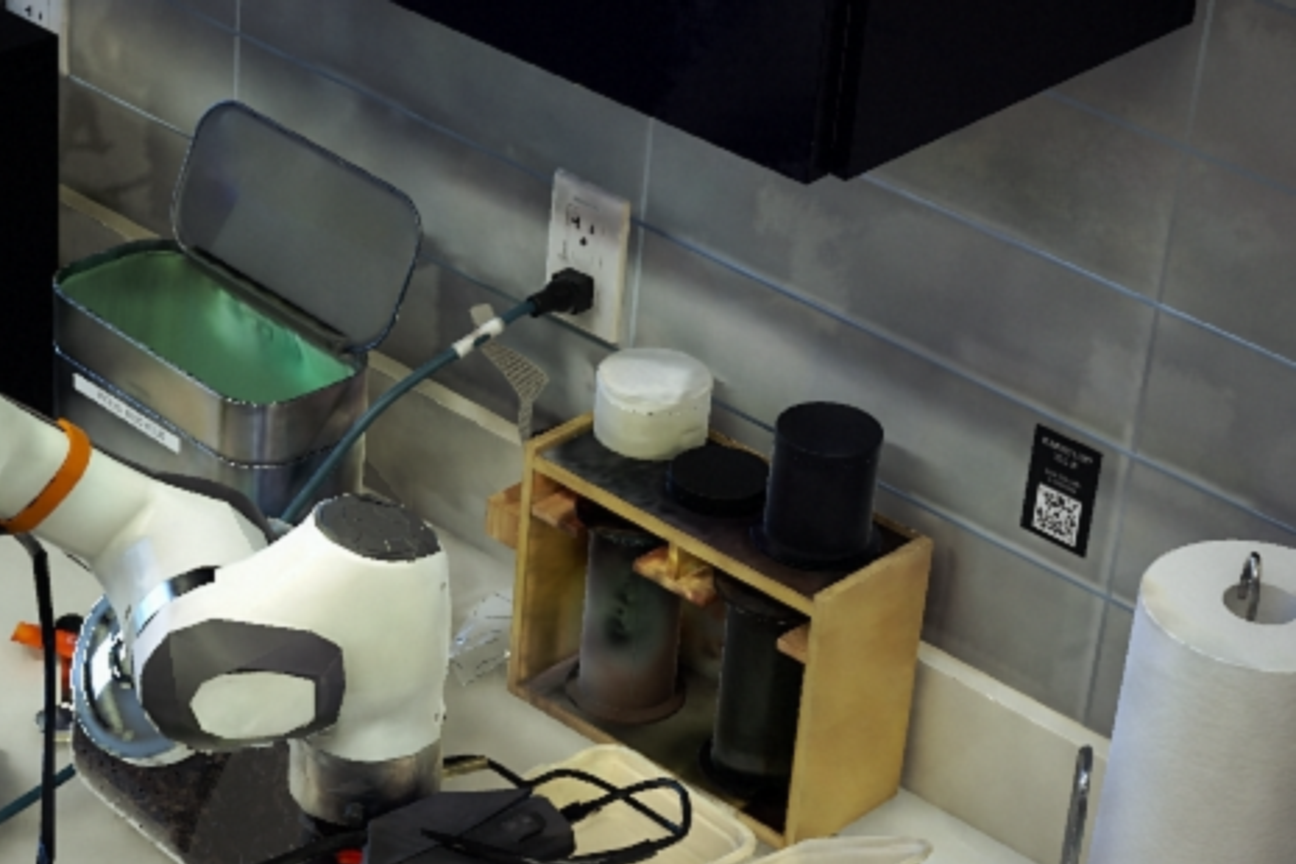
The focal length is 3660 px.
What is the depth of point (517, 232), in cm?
257.8
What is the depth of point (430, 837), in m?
2.040
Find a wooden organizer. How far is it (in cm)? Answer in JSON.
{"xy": [840, 709], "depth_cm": 235.2}
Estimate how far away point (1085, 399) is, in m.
2.259
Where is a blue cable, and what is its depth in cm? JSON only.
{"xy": [572, 285], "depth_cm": 252.0}
